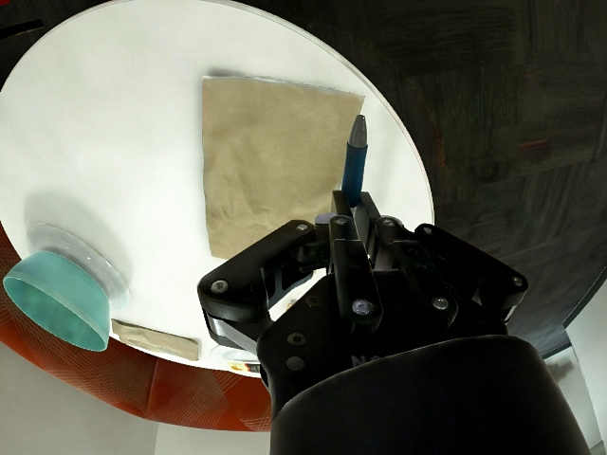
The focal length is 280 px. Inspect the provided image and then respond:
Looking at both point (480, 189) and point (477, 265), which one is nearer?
point (477, 265)

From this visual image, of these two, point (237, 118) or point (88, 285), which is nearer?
point (237, 118)

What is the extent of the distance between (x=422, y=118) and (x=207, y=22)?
961 millimetres

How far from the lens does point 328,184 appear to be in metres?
0.214

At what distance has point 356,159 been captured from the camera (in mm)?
142

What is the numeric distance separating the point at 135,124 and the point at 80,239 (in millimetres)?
181

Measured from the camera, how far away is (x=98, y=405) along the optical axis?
89.9 centimetres

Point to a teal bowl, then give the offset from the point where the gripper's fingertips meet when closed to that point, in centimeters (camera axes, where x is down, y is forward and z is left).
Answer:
(87, 321), offset (11.9, 6.5, 26.9)

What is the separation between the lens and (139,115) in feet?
0.570

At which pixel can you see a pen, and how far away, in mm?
(354,167), 145 mm

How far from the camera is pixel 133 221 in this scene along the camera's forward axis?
0.798 ft

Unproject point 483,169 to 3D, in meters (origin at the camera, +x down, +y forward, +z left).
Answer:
(-0.258, 1.051, -0.794)

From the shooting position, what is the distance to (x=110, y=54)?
0.456 feet

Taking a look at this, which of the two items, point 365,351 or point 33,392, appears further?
point 33,392

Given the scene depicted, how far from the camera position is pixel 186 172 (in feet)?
0.689

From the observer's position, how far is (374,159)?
0.205 metres

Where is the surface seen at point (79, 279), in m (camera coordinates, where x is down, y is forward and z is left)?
(0.060, 0.251, 0.261)

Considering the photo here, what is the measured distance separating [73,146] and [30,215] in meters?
0.156

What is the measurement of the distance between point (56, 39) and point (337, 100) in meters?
0.225
